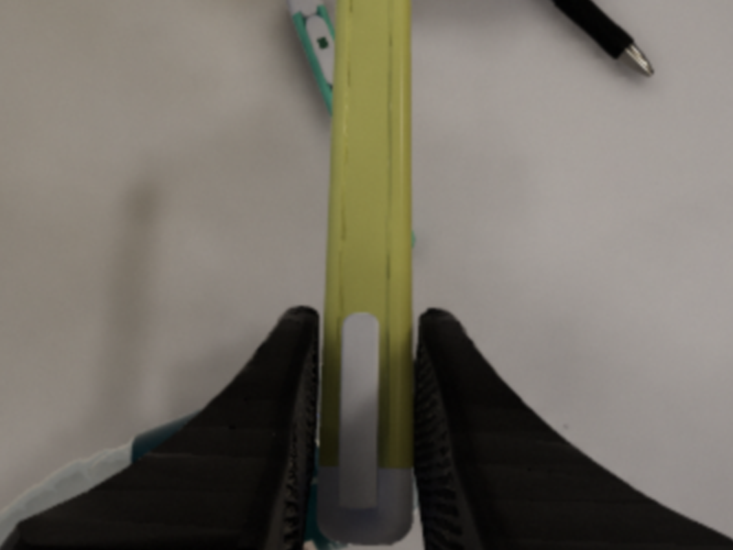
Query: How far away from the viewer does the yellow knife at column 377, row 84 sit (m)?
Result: Estimated at 0.126m.
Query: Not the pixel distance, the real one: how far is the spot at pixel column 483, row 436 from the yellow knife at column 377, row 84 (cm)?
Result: Roughly 7.2cm.
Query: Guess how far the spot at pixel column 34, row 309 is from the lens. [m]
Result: Approximately 0.276m.
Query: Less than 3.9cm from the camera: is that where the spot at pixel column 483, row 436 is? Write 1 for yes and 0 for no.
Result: 0
